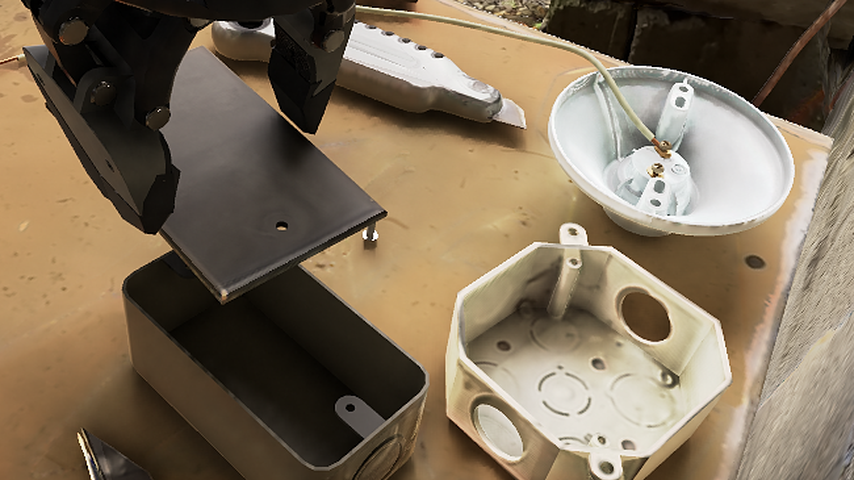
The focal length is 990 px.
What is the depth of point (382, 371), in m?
0.35
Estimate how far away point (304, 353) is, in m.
0.38
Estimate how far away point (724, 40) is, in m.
1.26
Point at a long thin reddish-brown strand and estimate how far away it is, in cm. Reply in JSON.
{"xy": [779, 69], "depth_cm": 114.9}
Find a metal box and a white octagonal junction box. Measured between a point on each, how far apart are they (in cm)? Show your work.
Metal box: at (306, 396), depth ≈ 37.0 cm
White octagonal junction box: at (580, 434), depth ≈ 37.0 cm
Gap in the image plane ≈ 10.3 cm
Depth gap = 37.0 - 37.0 = 0.0 cm
Distance = √(gap in the image plane² + depth gap²) = √(10.3² + 0.0²) = 10.3 cm
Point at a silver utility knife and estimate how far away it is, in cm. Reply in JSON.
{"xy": [446, 86], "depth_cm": 48.0}
